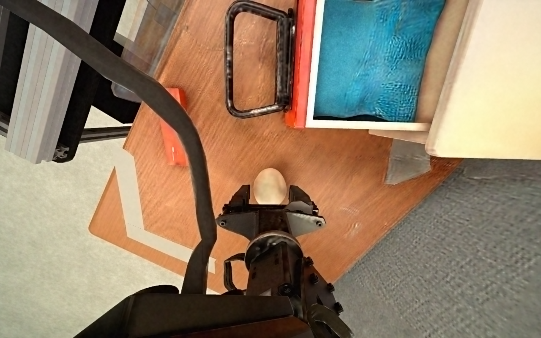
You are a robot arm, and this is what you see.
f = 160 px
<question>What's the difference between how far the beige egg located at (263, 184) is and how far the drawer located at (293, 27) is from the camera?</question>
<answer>6.9 cm</answer>
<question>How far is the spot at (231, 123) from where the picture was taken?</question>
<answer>21.4 cm</answer>
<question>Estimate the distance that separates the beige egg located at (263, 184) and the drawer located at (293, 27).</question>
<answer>15.4 cm</answer>
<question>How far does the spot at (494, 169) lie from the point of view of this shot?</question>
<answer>20.2 cm</answer>
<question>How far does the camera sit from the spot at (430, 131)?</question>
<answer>12.5 cm</answer>
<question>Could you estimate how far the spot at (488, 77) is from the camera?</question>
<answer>10.7 cm</answer>
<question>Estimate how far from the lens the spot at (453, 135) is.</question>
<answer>11.8 cm</answer>
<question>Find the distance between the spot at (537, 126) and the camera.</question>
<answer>11.7 cm</answer>
